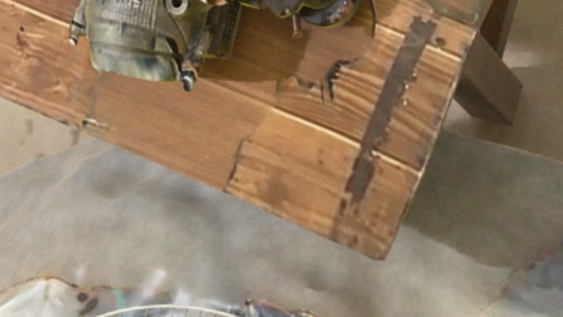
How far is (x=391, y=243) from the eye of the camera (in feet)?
11.901

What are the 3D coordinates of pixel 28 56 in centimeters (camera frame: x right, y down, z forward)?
(-21.5, -8.7, 366.9)

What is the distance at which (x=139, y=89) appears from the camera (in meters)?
3.652

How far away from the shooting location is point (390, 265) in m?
3.720

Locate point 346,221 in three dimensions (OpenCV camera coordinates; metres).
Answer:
(0.055, 0.053, 3.625)

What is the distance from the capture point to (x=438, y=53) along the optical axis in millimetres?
3612

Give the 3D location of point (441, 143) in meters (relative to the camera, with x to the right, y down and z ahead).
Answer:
(0.141, -0.013, 3.817)

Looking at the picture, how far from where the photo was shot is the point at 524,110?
4333mm

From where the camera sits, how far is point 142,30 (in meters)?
3.535

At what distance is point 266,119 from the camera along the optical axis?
3633mm

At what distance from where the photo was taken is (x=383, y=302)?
12.184 ft

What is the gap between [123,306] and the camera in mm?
3767
